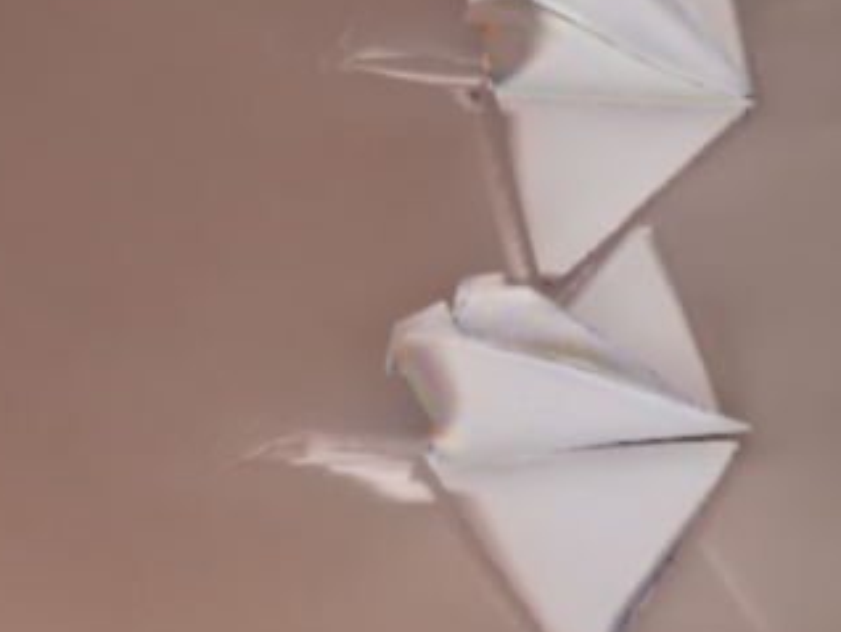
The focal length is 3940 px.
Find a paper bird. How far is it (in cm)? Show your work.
Position in the image: (609, 51)
Edges: (499, 104), (740, 33)
Apparent size = sqrt((740 - 499)**2 + (104 - 33)**2) = 251 px
Real size ~ 5.8 cm
Depth = focal length * real size / apparent size = 3940 * 5.8 / 251 = 91.0 cm
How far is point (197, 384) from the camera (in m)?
0.875
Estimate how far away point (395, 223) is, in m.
0.899
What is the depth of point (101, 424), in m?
0.875
